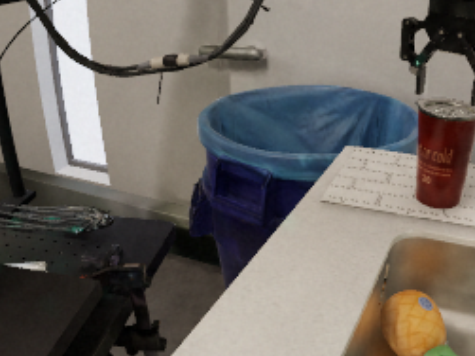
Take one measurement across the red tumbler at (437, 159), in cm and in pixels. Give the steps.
True size ≈ 7.5 cm
Edges: (416, 156), (469, 165)
Apparent size = √((469 - 416)² + (165 - 156)²) = 54 px
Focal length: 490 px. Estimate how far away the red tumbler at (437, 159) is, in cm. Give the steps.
Distance = focal length · true size / apparent size = 490 · 7.5 / 54 = 68.1 cm
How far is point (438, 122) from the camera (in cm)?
63.1
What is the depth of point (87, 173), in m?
2.207
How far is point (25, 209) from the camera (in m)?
0.741
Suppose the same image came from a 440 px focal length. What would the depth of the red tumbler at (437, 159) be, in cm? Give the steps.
Distance = focal length · true size / apparent size = 440 · 7.5 / 54 = 61.1 cm
